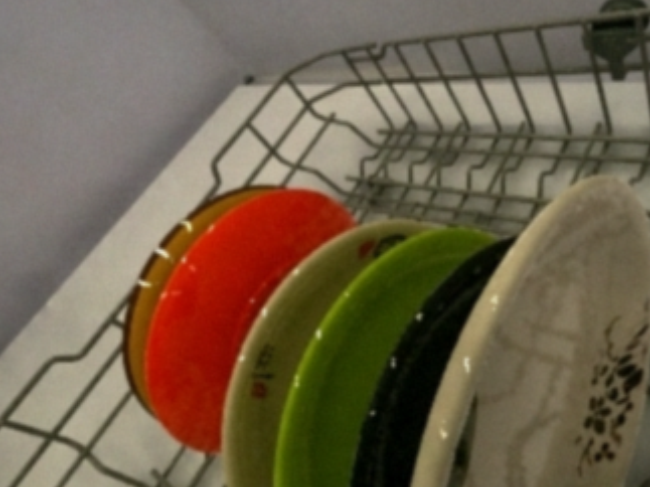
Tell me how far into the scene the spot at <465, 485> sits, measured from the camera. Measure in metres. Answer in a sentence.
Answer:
The estimated depth of the spot at <465, 485> from the camera is 0.119 m.
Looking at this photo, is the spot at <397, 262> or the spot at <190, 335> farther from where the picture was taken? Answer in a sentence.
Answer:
Ranking the spot at <397, 262> and the spot at <190, 335> by depth, the farther comes out as the spot at <190, 335>.
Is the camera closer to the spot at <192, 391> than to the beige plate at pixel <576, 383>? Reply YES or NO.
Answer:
NO.
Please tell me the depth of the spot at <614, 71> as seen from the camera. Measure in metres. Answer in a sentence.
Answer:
The distance from the camera to the spot at <614, 71> is 0.266 m.
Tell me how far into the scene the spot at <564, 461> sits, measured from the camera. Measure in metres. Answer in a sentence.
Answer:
From the lens, the spot at <564, 461> is about 0.168 m away.
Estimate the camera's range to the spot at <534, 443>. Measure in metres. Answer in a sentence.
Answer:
Seen from the camera, the spot at <534, 443> lies at a depth of 0.145 m.
